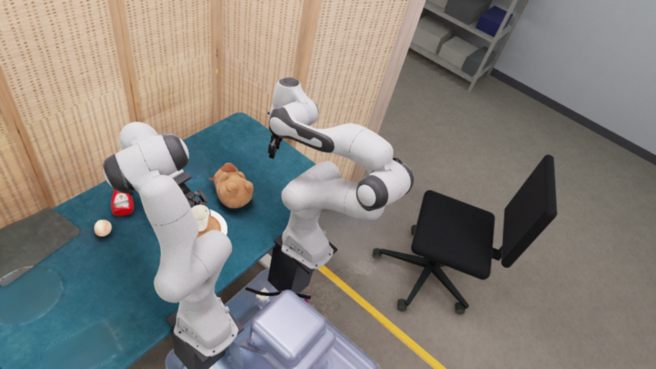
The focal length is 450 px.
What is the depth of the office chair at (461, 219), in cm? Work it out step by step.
Real span: about 60.9 cm
Opposite edges: (432, 190), (510, 267)
Span in the image = sqrt((510 - 432)^2 + (267 - 190)^2) = 110 px
Depth = focal length * real span / span in the image = 450 * 60.9 / 110 = 249.1 cm
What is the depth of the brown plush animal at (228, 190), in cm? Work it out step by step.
Real span: about 14.9 cm
Opposite edges: (219, 199), (244, 175)
Span in the image = sqrt((244 - 219)^2 + (199 - 175)^2) = 35 px
Depth = focal length * real span / span in the image = 450 * 14.9 / 35 = 191.6 cm
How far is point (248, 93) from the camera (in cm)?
240.8
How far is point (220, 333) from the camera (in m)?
1.457
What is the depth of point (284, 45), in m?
2.071
